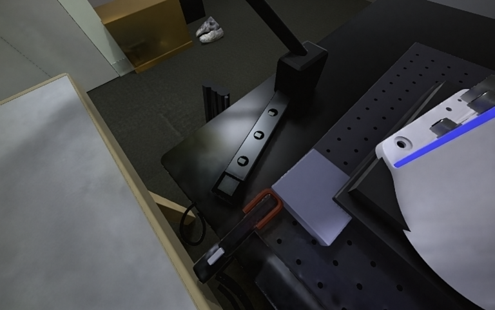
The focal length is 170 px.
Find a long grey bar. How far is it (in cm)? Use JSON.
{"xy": [236, 174], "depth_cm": 21.6}
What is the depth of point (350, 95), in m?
0.294
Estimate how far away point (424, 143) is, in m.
0.164
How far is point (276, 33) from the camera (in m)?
0.231
